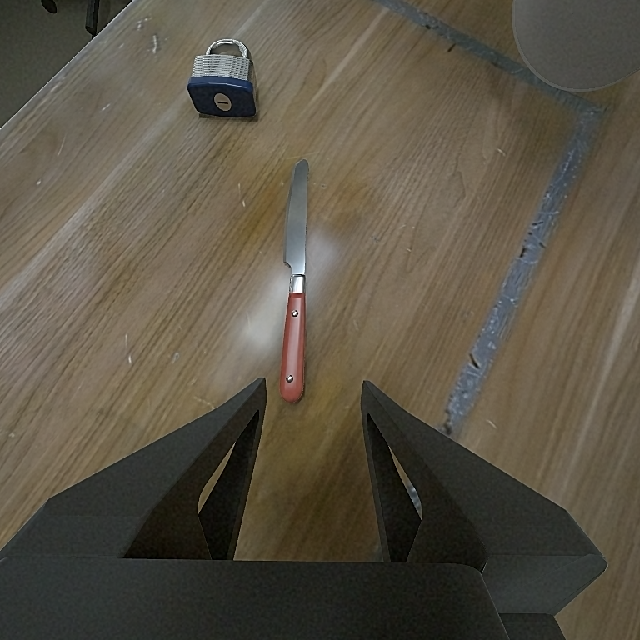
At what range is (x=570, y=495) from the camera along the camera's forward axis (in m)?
0.189

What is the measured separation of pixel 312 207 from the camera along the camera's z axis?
219 millimetres

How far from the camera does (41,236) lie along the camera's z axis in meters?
0.204

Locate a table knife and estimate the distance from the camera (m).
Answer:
(288,367), 0.184 m

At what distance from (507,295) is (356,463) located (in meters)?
0.192

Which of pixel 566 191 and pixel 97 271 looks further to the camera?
pixel 566 191

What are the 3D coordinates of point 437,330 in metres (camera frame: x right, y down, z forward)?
(0.100, 0.009, 0.206)

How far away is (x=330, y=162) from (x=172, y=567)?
26.7cm

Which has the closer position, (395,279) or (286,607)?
(286,607)

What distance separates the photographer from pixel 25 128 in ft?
0.720

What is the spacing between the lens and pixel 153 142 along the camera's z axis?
22.3 cm

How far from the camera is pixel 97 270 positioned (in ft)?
0.661

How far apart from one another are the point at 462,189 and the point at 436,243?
0.062m

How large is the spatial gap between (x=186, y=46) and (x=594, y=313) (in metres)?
0.461

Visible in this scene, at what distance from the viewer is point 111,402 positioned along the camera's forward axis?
185mm

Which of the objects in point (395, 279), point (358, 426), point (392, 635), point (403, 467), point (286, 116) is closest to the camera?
point (392, 635)

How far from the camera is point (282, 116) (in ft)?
0.766

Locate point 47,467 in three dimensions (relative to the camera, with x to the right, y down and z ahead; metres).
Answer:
(-0.197, 0.107, 0.176)
